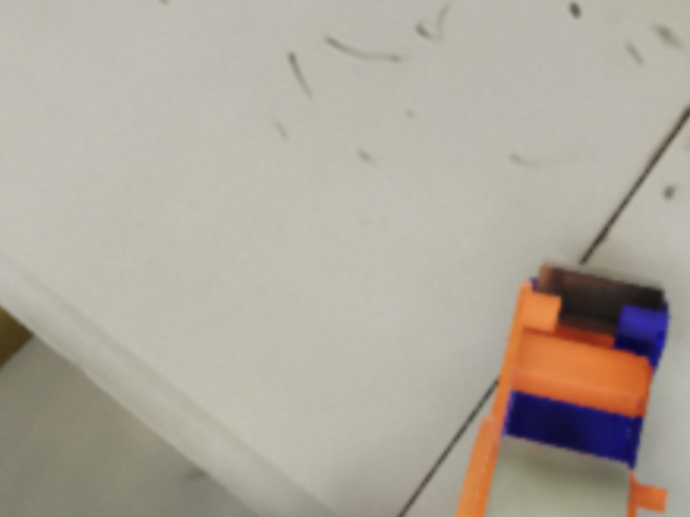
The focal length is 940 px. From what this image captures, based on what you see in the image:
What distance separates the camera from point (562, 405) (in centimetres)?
38.7

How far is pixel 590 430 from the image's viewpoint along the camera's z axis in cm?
38.2

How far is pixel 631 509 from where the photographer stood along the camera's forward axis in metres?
0.296

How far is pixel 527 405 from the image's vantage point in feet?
1.279

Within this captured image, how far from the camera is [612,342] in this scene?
37.0 cm

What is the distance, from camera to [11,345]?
968 mm
